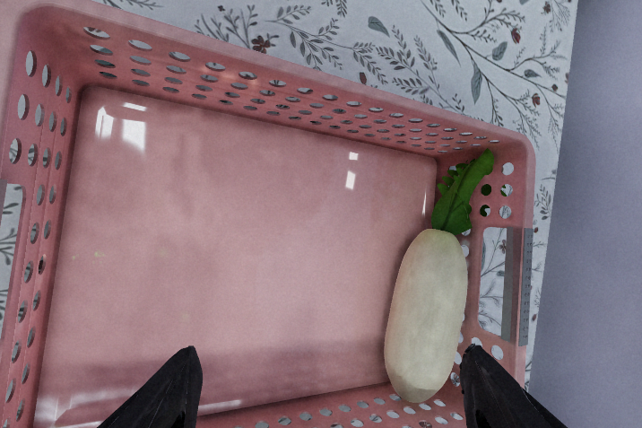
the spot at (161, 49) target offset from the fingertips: 7 centimetres left, 7 centimetres up and 9 centimetres forward
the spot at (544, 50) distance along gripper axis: 36 centimetres
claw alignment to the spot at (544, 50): 25 centimetres right and 4 centimetres up
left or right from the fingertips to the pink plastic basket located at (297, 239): left
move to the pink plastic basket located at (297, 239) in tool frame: 2 centimetres left, 6 centimetres down and 13 centimetres forward
